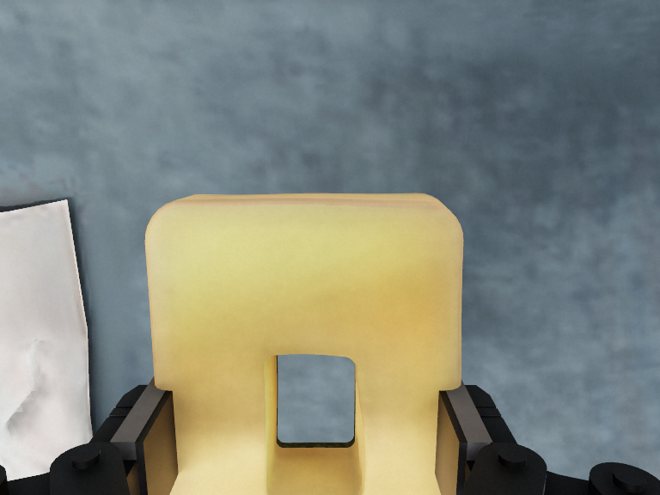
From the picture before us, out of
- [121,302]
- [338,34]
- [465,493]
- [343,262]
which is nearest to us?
[465,493]

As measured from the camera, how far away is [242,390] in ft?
0.418

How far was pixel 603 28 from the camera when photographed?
0.706ft

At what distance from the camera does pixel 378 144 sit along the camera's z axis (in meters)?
0.225

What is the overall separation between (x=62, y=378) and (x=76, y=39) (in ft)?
0.456

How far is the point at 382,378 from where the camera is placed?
0.127 meters

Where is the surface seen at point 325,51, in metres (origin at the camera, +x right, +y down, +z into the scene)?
(-0.002, -0.077, 0.217)

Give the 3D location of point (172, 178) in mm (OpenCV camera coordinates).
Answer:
(-65, -29, 228)

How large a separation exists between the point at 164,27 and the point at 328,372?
160 mm

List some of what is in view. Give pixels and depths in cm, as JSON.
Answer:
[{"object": "yellow block", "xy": [316, 259], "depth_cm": 12.0}]

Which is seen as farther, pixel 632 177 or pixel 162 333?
pixel 632 177

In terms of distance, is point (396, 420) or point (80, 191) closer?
point (396, 420)

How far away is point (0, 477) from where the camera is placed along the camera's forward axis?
9.5cm

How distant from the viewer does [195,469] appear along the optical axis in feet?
0.434

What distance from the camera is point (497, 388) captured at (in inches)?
9.83

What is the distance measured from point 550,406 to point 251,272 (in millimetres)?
189

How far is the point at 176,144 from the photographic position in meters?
0.225

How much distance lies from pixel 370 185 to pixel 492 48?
0.072 meters
